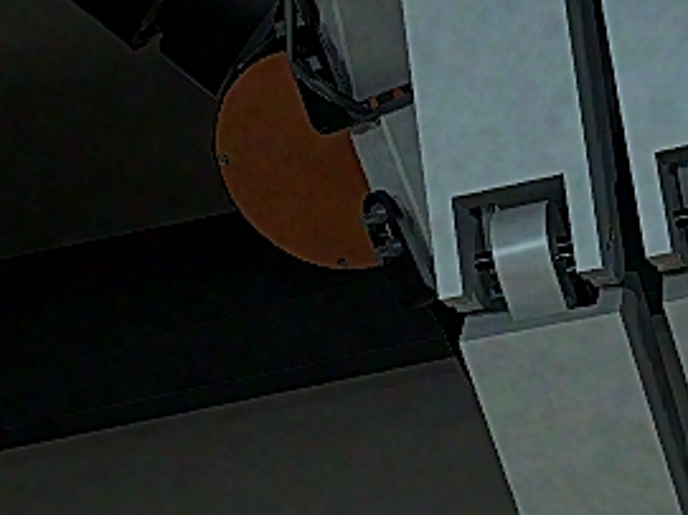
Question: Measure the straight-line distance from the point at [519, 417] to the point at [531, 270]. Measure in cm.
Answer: 2.6

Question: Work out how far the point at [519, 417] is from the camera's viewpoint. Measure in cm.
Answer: 34.8

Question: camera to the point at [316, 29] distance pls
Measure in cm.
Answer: 45.9

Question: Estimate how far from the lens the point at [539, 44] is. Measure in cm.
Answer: 34.0

